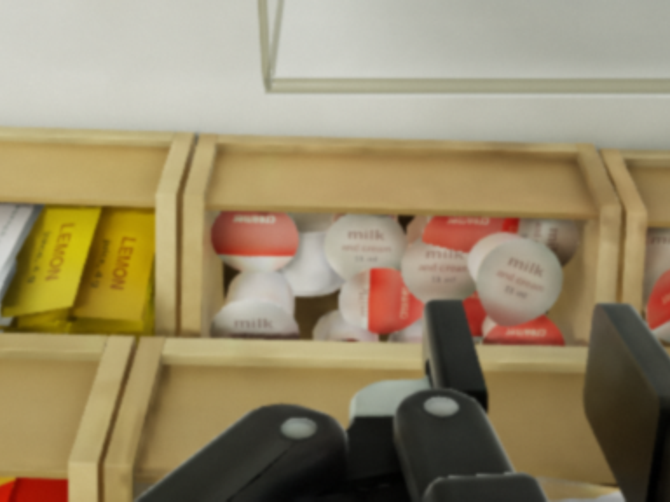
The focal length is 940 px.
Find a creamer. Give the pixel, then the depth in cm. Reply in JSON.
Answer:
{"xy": [353, 239], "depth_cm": 37.3}

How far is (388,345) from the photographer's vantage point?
280 millimetres

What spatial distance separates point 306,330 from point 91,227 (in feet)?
0.39

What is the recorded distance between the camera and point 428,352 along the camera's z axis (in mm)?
150

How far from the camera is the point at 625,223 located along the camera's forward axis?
35.2 cm

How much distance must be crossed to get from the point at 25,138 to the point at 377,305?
15.8 cm

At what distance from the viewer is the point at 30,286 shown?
1.118ft

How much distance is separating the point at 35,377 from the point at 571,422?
0.15 meters

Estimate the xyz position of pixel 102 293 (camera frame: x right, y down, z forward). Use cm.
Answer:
(-8.5, 1.6, 34.3)

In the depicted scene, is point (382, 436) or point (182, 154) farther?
point (182, 154)

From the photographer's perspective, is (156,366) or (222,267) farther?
(222,267)

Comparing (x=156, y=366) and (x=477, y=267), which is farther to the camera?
(x=477, y=267)

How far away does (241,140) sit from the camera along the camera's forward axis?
38.5 centimetres

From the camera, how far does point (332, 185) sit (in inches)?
14.30

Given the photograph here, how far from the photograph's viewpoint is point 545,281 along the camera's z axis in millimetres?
354

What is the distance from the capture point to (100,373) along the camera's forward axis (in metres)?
0.27

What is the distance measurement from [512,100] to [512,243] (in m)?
0.07

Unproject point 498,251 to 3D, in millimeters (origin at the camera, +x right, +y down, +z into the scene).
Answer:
(61, 0, 349)
